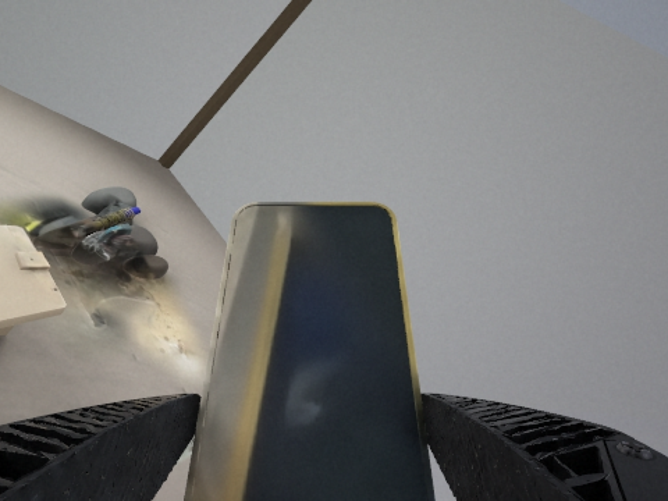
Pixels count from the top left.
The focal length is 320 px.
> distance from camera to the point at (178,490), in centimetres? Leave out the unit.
99.2
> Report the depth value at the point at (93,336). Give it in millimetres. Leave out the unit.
1164
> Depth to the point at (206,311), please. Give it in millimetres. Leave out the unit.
1832
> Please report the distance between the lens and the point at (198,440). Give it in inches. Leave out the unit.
3.8
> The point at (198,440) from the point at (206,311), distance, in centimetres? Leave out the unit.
189.3
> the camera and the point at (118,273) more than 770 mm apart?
Yes.
